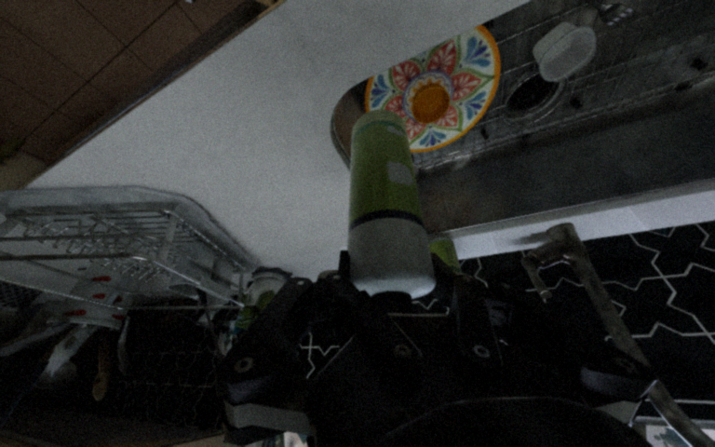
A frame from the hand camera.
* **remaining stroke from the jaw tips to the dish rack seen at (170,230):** 24.0 cm.
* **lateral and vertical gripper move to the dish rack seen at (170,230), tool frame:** Left 35.2 cm and down 4.9 cm.
